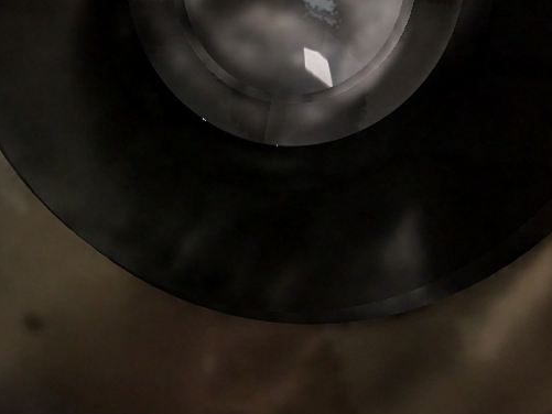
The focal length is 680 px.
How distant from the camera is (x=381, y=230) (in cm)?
7.5

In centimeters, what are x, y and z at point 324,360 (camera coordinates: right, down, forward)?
(0.5, 1.5, 6.6)

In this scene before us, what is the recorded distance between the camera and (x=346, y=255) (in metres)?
0.074

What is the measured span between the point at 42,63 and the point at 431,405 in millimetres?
52

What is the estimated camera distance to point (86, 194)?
0.071 metres

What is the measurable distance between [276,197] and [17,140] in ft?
0.095

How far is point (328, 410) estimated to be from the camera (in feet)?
0.202

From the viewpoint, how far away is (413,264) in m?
0.071

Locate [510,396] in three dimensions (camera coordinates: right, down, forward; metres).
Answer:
(0.020, 0.017, 0.059)

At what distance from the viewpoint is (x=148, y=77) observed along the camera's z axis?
79mm

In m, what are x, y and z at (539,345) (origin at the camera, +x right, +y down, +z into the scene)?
(0.024, 0.013, 0.062)

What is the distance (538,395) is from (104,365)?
0.125 feet

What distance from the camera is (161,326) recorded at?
0.066m

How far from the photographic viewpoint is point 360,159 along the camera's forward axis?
0.262ft

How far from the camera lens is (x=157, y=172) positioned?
7.7 centimetres
